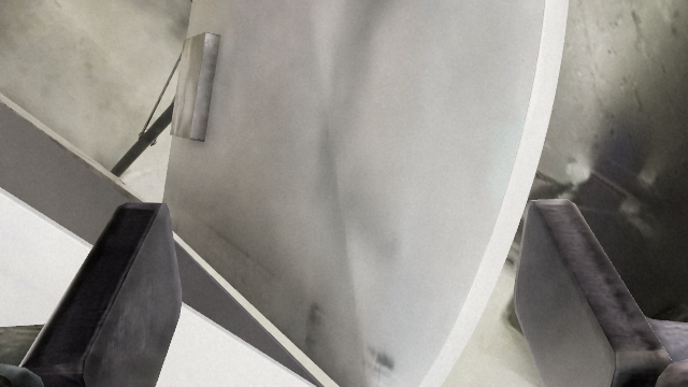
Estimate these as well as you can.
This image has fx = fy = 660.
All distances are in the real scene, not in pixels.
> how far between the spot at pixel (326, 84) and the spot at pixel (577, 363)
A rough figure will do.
0.26 m
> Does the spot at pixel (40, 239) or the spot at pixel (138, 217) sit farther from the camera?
the spot at pixel (40, 239)
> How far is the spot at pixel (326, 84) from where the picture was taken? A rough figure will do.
0.32 m
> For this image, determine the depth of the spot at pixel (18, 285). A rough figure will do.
0.19 m
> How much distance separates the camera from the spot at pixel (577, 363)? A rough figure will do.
0.08 m
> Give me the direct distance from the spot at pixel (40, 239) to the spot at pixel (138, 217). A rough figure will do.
0.11 m
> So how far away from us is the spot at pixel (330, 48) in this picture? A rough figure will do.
0.33 m
